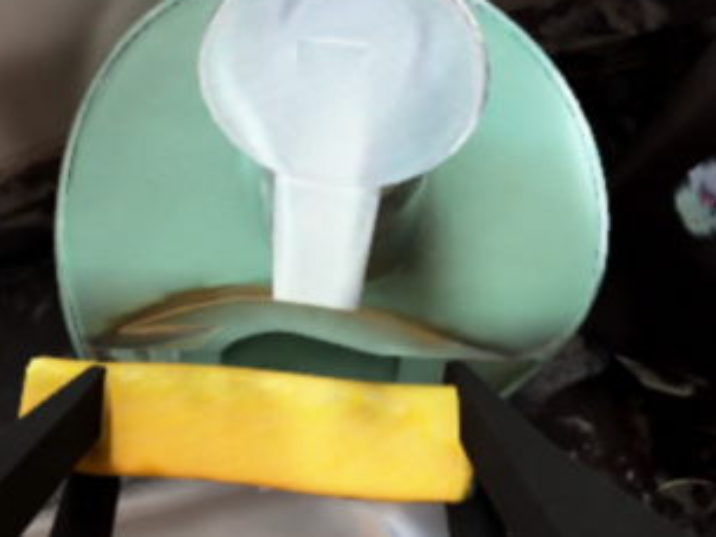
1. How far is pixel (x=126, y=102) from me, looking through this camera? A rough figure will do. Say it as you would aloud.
twelve centimetres
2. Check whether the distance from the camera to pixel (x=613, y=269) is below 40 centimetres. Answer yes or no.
yes
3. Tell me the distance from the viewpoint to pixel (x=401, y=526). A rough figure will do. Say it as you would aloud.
thirty-three centimetres
